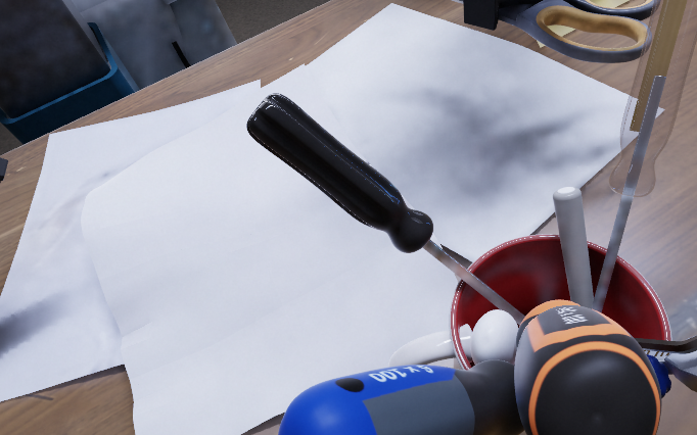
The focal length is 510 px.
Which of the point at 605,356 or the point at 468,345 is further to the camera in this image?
the point at 468,345

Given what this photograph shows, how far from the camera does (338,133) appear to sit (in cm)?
44.1

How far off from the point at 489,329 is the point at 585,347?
0.099m

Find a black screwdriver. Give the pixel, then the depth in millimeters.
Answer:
(385, 208), 211 millimeters

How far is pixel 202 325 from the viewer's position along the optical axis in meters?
0.350

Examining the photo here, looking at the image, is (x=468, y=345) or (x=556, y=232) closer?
(x=468, y=345)

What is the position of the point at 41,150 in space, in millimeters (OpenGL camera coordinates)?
(-294, 63, -510)

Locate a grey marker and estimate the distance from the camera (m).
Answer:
(579,272), 0.234 m

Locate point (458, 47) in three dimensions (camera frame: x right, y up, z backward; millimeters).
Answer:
(103, 158, -479)

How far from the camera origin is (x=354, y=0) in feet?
1.856

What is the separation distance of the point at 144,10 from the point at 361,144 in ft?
1.608

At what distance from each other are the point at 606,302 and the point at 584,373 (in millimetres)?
172

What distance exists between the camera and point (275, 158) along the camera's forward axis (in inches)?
17.12

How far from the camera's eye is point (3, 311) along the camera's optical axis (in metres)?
0.394

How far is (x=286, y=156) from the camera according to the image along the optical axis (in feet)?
0.673

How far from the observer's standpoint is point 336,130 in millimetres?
442

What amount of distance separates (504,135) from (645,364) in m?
0.322

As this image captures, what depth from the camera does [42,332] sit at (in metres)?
0.376

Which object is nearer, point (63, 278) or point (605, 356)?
point (605, 356)
